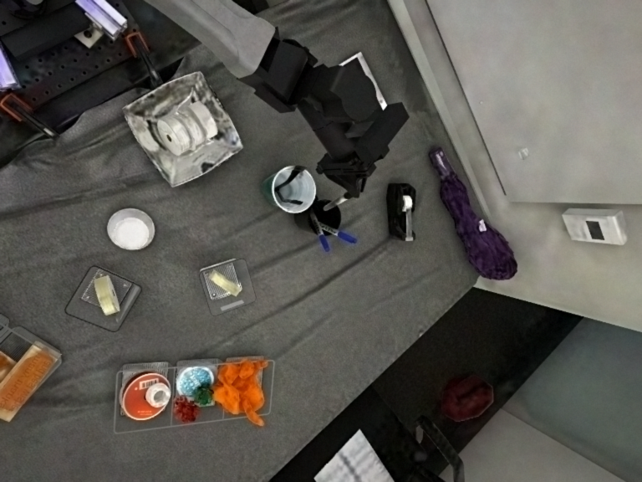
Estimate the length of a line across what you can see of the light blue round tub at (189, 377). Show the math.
Physical size ≈ 8.1 cm
Edges: (175, 384), (213, 381)
Apparent size = √((213 − 175)² + (384 − 381)²) = 38 px
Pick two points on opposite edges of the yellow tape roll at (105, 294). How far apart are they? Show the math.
Physical size ≈ 7.3 cm
Edges: (100, 277), (112, 313)
Apparent size = √((112 − 100)² + (313 − 277)²) = 38 px
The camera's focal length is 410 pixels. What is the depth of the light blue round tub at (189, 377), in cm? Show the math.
Depth = focal length × physical size ÷ apparent size = 410 × 8.1 ÷ 38 = 87.4 cm
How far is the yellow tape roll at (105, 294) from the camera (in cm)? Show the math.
Depth = focal length × physical size ÷ apparent size = 410 × 7.3 ÷ 38 = 78.8 cm
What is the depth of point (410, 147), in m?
1.13
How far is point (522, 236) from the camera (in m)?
1.20
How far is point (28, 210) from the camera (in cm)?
79.1
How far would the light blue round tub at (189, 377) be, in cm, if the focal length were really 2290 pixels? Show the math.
Depth = focal length × physical size ÷ apparent size = 2290 × 8.1 ÷ 38 = 488.1 cm
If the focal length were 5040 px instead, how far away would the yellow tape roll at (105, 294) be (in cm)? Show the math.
Depth = focal length × physical size ÷ apparent size = 5040 × 7.3 ÷ 38 = 968.2 cm
